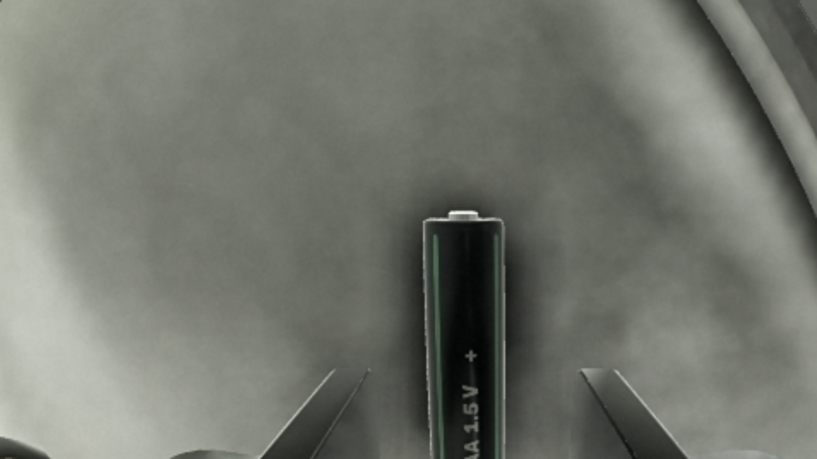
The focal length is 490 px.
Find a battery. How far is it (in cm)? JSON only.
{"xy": [466, 425], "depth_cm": 7.9}
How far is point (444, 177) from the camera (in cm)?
9.4
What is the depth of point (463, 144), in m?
0.094
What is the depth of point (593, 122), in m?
0.094
